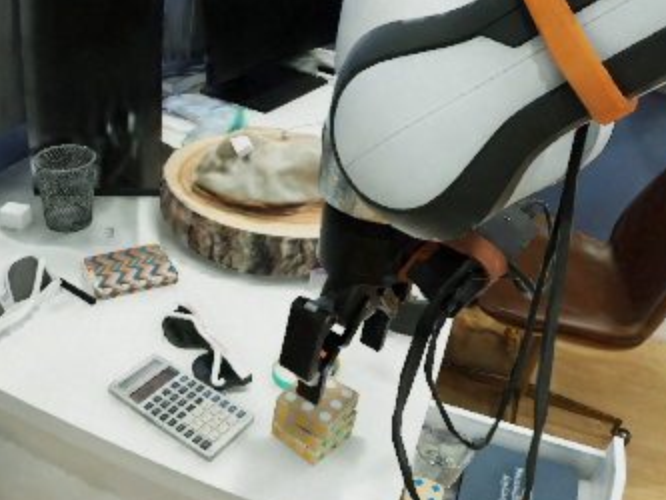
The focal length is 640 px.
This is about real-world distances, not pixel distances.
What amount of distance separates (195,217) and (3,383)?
0.319 metres

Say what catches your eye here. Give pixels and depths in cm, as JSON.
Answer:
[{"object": "brown chair", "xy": [655, 253], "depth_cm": 141.0}, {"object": "grey calculator", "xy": [205, 411], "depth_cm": 58.7}]

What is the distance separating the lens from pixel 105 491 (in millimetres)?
714

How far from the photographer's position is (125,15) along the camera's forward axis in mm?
784

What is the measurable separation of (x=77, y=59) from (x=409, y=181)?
0.704 metres

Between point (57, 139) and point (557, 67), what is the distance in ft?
2.657

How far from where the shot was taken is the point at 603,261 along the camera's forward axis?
1576mm

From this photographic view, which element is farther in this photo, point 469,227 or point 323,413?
point 323,413

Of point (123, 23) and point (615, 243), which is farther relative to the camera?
point (615, 243)

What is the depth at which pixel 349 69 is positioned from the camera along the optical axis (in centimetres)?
27.1

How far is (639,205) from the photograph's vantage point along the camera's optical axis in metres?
1.501

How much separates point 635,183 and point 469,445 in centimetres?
181.0

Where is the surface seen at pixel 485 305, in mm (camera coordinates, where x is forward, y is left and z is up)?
(1315, -321, -114)

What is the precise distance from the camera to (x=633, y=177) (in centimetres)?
186.4

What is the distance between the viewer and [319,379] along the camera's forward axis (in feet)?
1.576

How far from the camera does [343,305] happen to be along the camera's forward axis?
1.482 feet

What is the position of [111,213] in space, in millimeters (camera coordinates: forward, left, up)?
(887, 322, 55)

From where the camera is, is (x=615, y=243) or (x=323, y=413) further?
(x=615, y=243)
